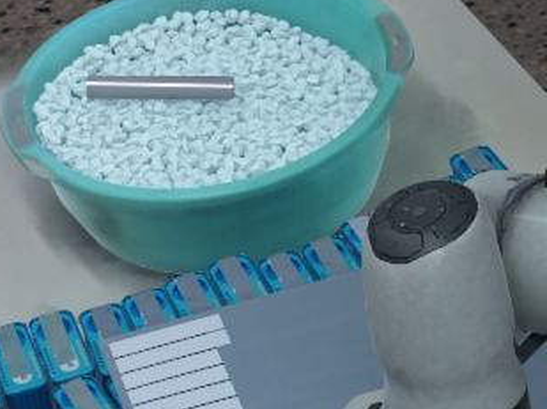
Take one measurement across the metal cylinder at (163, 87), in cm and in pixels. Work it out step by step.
Real span ≈ 11.9 cm
Opposite edges: (86, 87), (234, 87)
Span in pixels = 234 - 86 = 148 px
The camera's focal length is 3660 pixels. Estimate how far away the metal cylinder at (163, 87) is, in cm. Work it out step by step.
Distance from the camera = focal length · real span / span in pixels = 3660 · 11.9 / 148 = 294.3 cm
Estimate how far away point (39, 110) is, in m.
2.926
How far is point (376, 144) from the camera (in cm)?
287.4
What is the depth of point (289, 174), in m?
2.792
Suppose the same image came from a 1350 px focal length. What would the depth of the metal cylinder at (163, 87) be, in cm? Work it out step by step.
Distance from the camera = focal length · real span / span in pixels = 1350 · 11.9 / 148 = 108.5 cm
